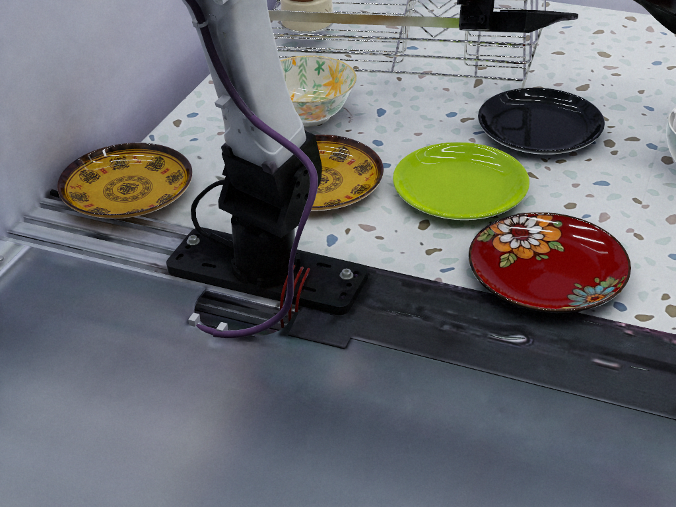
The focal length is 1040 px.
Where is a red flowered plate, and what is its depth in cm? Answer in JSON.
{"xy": [573, 278], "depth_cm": 103.9}
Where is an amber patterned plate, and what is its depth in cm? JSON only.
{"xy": [97, 174], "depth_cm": 121.5}
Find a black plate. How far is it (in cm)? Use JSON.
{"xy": [530, 133], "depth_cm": 126.7}
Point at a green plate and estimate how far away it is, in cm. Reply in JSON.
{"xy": [492, 178], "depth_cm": 118.8}
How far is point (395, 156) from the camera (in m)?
1.240
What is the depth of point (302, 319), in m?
1.002
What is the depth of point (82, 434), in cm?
89.1
